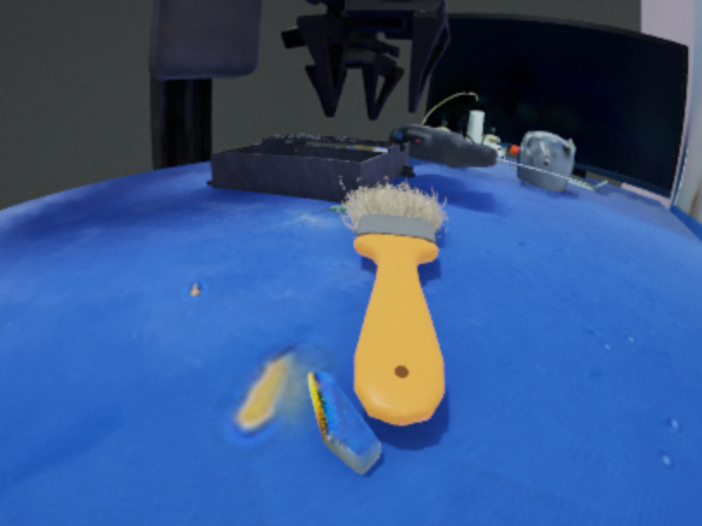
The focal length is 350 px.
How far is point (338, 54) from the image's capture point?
268 millimetres

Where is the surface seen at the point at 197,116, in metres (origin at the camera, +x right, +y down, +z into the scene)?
(-0.281, -0.271, 0.565)

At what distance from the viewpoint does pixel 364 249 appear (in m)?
0.139

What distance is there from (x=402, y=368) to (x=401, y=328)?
15 mm

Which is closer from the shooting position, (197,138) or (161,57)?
(161,57)

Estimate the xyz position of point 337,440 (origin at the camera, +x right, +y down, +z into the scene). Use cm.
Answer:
(-0.3, 3.4, 6.2)

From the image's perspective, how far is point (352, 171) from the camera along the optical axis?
8.83 inches

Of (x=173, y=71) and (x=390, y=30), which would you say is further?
(x=173, y=71)

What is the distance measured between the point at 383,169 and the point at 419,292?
19.3cm

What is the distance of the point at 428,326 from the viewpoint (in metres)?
0.088

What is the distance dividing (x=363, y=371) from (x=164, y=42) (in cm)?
52.1

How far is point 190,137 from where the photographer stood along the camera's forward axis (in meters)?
0.559

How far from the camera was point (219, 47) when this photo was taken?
0.430m

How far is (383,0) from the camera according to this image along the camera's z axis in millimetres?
199

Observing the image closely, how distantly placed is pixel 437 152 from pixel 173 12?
425mm

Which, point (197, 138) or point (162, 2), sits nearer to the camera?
point (162, 2)

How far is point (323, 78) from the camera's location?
9.87 inches
